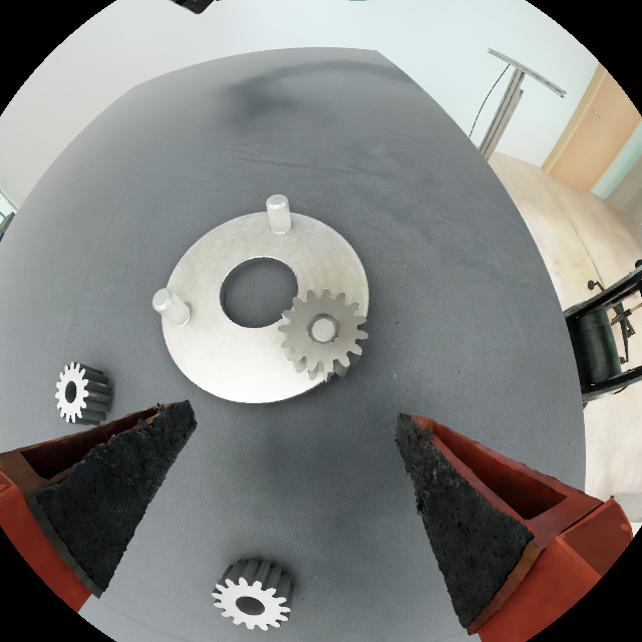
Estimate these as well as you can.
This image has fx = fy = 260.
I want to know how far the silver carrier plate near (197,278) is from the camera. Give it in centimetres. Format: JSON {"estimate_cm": 16.2}
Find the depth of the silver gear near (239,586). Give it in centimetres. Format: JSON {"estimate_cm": 7.8}
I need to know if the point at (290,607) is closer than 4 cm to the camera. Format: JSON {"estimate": false}
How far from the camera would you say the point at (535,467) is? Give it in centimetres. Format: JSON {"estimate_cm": 11.9}
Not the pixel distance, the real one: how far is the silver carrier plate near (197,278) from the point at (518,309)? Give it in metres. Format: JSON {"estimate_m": 0.238}
